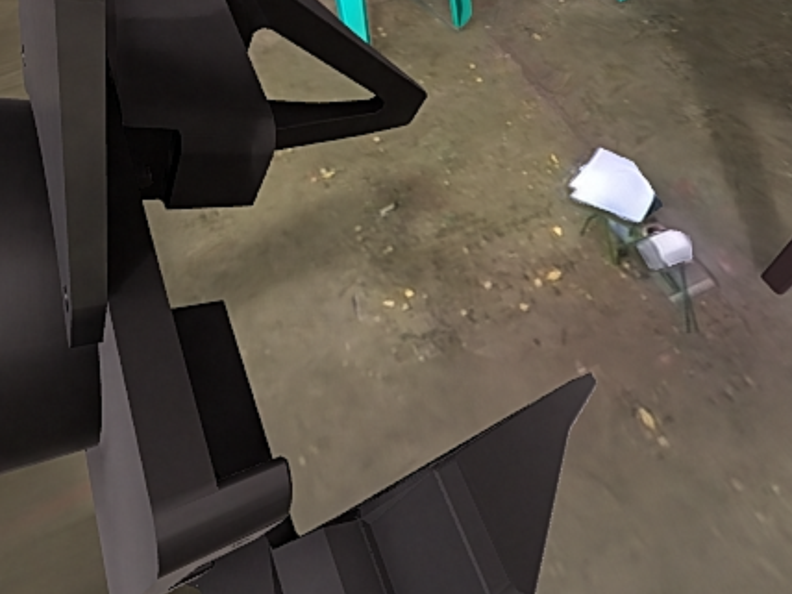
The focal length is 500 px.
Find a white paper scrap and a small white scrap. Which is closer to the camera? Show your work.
White paper scrap: at (594, 185), depth ≈ 78.9 cm
Small white scrap: at (665, 243), depth ≈ 71.5 cm
Depths: 71.5 < 78.9
Answer: small white scrap
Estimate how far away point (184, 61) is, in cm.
8.0
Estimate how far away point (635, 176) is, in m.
0.761
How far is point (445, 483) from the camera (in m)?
0.061
